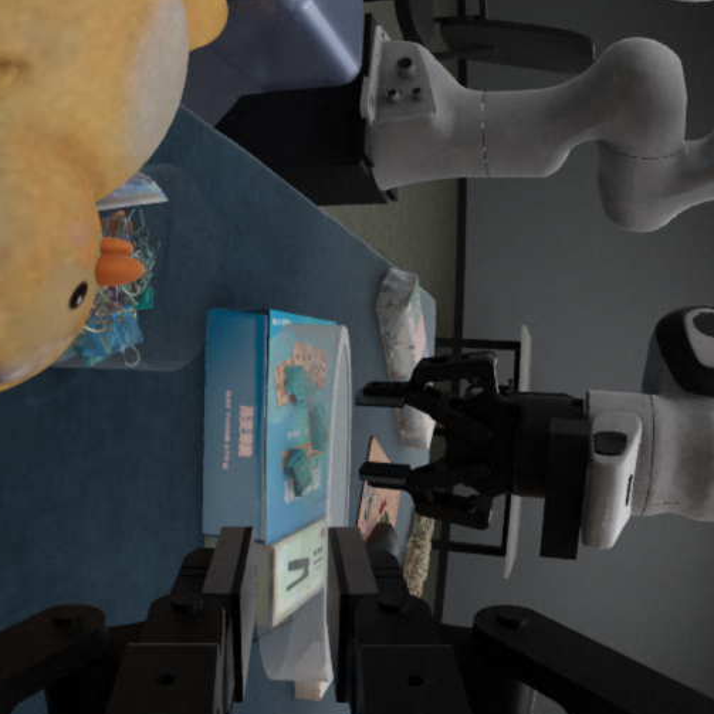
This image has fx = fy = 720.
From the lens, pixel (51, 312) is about 196 mm away.
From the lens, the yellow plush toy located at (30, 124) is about 195 mm away.
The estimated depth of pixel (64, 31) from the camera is 190 mm.
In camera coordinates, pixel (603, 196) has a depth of 877 mm.
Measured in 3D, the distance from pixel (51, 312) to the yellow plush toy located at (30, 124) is 59 mm.
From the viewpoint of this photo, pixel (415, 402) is 523 mm away.
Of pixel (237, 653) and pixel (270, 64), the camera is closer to pixel (237, 653).
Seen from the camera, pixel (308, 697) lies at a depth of 681 mm.
